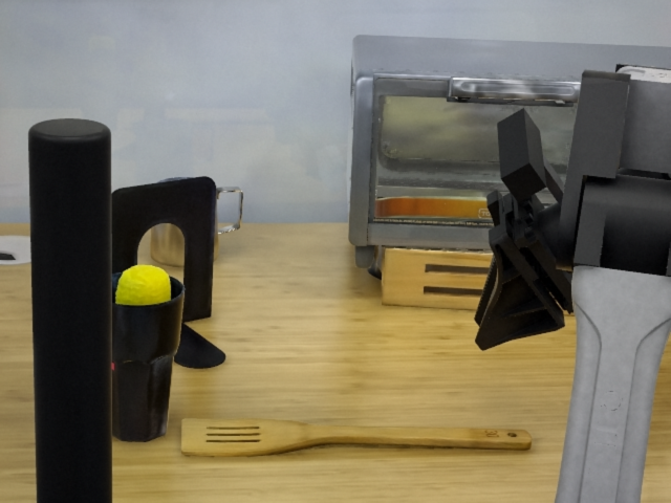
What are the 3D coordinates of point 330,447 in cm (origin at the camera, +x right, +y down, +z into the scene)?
(-0.4, 16.7, 119.4)

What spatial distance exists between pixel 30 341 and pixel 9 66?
430 millimetres

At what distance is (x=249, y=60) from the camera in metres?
1.706

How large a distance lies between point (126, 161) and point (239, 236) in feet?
0.568

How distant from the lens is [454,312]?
1487 mm

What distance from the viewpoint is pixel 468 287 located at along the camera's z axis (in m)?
1.484

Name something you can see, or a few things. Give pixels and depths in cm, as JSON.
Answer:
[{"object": "wooden slotted spatula", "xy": [255, 437], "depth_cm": 119.0}, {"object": "wooden slotted stand", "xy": [399, 287], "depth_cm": 148.6}]

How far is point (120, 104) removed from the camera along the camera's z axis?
66.68 inches

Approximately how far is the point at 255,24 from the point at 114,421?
66.6 cm

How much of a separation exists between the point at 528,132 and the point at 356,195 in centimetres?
37.7

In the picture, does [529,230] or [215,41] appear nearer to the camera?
[529,230]

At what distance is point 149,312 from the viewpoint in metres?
1.131

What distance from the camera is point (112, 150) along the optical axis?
1709mm

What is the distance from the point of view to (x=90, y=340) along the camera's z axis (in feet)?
2.025

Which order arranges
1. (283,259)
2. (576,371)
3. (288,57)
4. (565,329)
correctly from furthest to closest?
1. (288,57)
2. (283,259)
3. (565,329)
4. (576,371)

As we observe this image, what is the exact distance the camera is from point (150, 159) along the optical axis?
5.647 feet

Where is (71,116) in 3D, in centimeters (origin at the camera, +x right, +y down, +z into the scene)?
(-31.6, -16.1, 168.8)

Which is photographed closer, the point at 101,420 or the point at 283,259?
the point at 101,420
